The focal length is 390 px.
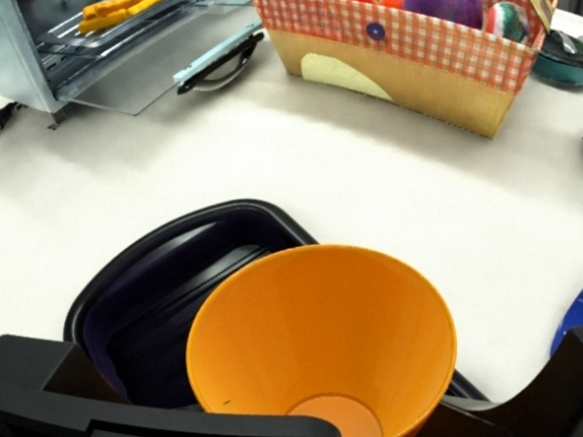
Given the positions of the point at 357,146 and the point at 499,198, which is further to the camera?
the point at 357,146

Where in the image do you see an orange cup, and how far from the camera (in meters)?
[381, 325], 0.145 meters

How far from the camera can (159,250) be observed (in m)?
0.229

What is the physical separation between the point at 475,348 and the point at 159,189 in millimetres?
252

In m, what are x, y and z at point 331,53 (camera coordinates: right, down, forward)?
(0.036, -0.150, 0.336)

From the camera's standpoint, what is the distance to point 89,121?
1.282ft

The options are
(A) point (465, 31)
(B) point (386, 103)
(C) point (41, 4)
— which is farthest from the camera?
(C) point (41, 4)

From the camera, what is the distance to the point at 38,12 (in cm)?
42.0

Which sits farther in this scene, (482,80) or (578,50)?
(578,50)

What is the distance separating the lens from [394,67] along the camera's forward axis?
0.305 metres

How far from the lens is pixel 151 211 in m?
0.287

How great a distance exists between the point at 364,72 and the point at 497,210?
0.168 metres

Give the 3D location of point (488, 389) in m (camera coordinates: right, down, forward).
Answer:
(0.104, 0.090, 0.176)

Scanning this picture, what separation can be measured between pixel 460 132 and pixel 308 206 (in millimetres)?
152

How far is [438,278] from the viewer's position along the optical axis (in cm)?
22.5

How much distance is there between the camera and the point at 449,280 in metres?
0.223

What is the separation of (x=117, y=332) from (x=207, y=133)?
0.635 ft

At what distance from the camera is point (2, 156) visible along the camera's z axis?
0.379 metres

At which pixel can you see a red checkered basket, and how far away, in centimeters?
(471, 70), 25.6 centimeters
